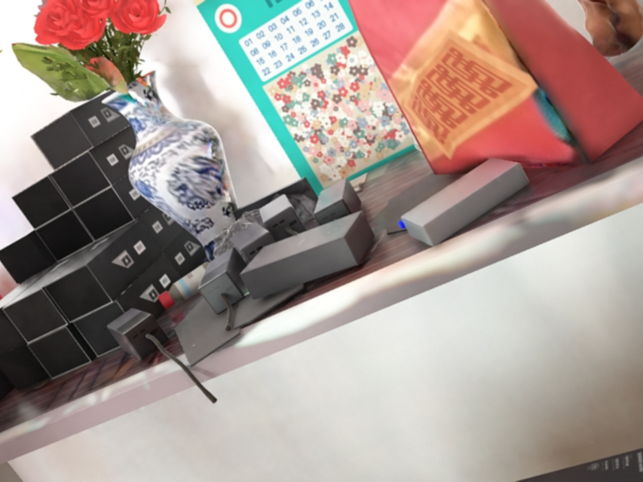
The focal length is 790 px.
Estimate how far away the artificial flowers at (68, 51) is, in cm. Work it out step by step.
Actual span: about 21.1 cm
Opposite edges: (13, 51), (140, 51)
Span in pixels = 140 - 13 = 127 px
Depth = focal length * actual span / span in pixels = 790 * 21.1 / 127 = 131.3 cm
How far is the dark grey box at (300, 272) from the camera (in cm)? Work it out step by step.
Actual span: about 18.8 cm
Opposite edges: (251, 298), (374, 234)
Span in pixels = sqrt((374 - 251)^2 + (298 - 234)^2) = 139 px
Depth = focal length * actual span / span in pixels = 790 * 18.8 / 139 = 106.8 cm
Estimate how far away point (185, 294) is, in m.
1.353
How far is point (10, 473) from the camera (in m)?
2.096
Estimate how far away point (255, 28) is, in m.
1.424
